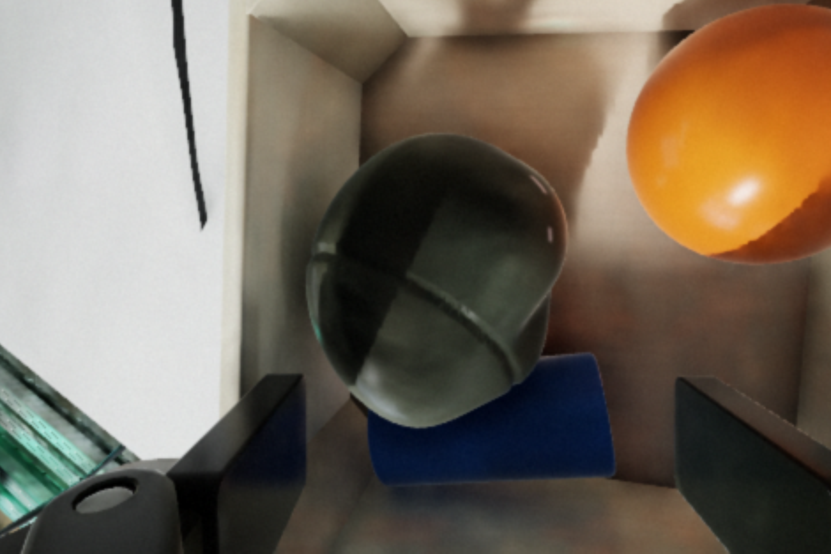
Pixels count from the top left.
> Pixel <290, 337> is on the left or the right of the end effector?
Left
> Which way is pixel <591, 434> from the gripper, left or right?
Right
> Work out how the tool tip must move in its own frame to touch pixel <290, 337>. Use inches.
1.7 in to the left / 0.5 in up / 0.5 in forward
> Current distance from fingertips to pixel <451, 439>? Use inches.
0.8 in
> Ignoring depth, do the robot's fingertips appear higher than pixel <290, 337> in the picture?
No
